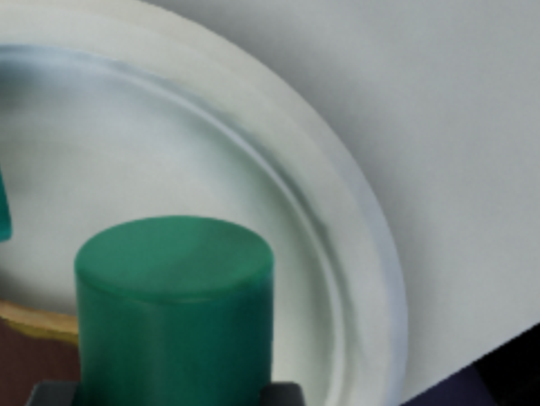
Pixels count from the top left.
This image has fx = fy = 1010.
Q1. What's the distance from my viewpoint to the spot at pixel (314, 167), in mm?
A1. 189

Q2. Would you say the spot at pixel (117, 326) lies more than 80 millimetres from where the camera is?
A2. yes

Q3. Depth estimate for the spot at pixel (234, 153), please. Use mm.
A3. 193

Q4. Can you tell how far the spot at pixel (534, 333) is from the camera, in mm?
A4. 406

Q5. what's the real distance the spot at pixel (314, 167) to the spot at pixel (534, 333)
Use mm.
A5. 245

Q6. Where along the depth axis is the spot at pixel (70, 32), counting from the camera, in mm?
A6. 175

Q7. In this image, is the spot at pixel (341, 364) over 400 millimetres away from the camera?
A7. no

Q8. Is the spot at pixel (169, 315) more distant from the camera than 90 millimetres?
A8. yes

